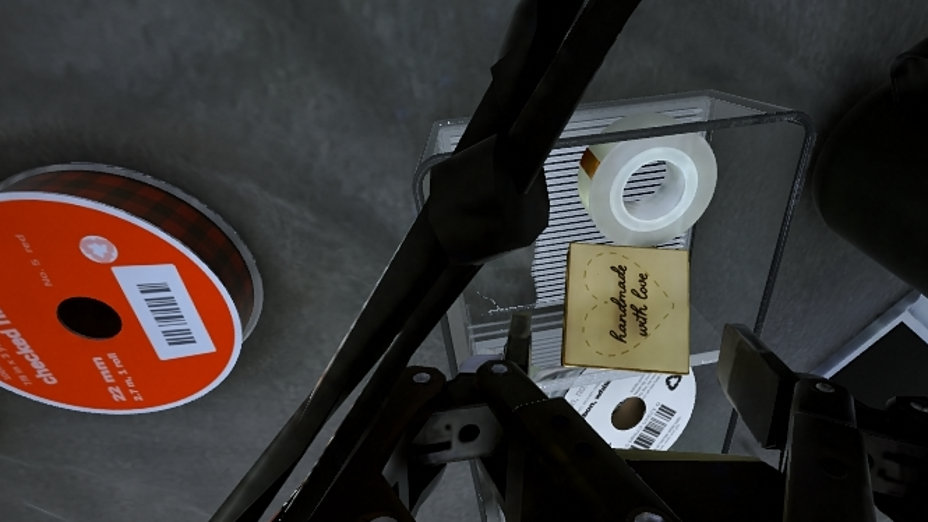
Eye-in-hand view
**Question:** For a two-finger grasp, how wide is the small cream box, in inches?
**Answer:** 2.0 inches

**Question:** Guess how far the small cream box is from the lens. [inches]
**Answer:** 7.6 inches

